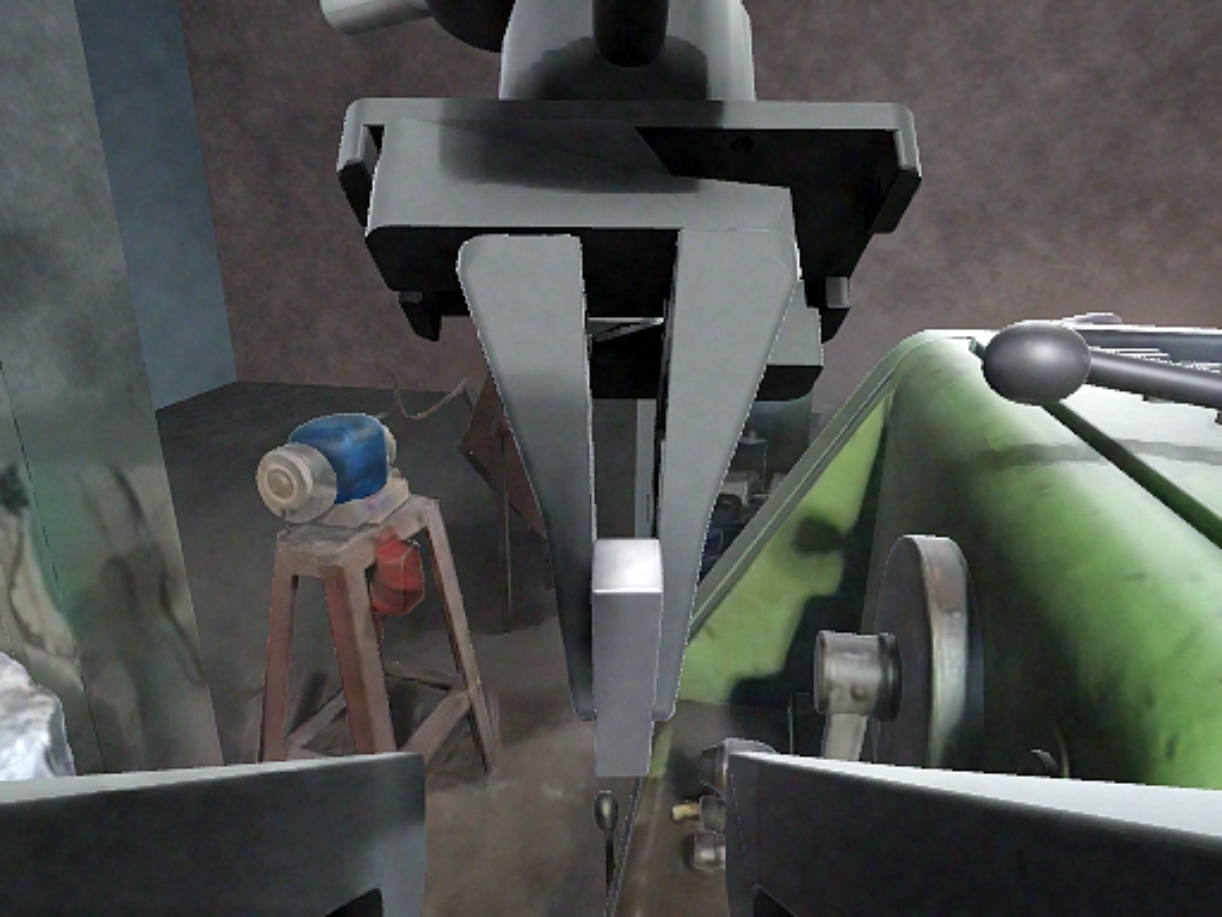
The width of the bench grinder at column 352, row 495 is 26.2 cm.
